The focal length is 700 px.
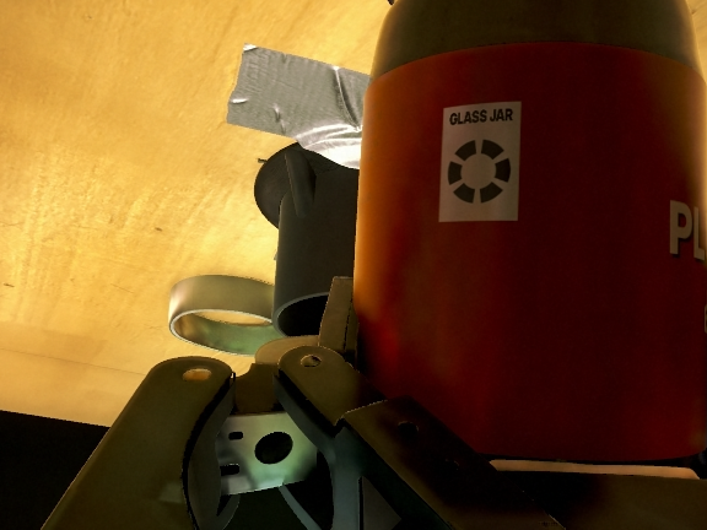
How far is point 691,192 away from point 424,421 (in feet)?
0.22

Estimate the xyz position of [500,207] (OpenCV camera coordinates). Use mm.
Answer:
(25, -10, 117)

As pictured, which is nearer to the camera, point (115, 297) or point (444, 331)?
point (444, 331)

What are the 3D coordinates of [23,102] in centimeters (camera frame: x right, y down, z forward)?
(-13.3, -6.6, 28.6)

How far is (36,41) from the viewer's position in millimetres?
254

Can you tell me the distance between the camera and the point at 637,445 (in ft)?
0.37

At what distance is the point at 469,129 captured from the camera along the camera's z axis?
0.395 ft

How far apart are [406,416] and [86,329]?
469mm

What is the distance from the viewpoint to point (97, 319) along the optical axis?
0.50 m

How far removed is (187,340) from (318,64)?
0.26 m

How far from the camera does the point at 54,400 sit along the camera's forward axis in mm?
708

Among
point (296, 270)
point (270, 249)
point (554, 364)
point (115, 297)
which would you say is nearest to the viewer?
point (554, 364)

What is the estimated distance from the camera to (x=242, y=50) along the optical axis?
253 mm

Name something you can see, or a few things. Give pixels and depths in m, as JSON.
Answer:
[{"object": "tape roll", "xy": [220, 334], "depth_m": 0.486}]

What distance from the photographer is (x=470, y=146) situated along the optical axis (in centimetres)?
12.0

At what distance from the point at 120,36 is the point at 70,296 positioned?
25.9 cm

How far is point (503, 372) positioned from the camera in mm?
114
